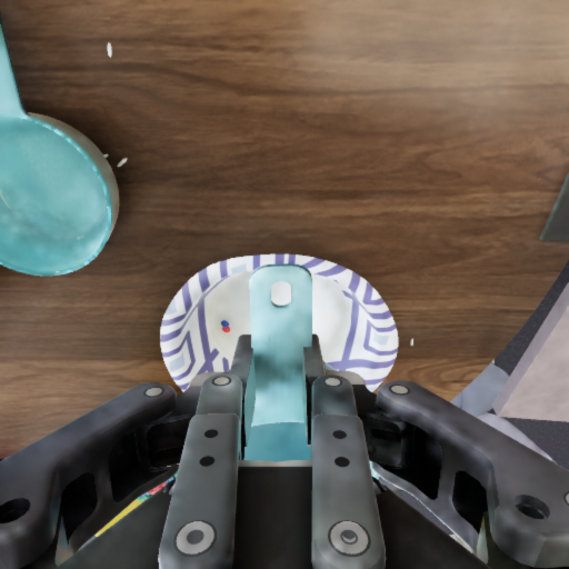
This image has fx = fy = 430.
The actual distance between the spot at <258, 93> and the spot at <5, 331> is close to 246 millimetres.
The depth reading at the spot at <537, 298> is 300 millimetres.
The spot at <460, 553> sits 75 millimetres from the camera.
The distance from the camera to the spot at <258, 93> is 221 millimetres.
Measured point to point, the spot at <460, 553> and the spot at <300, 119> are 205 millimetres apart.
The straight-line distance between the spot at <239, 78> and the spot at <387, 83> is 75 millimetres.
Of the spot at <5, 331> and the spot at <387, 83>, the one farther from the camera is the spot at <5, 331>.
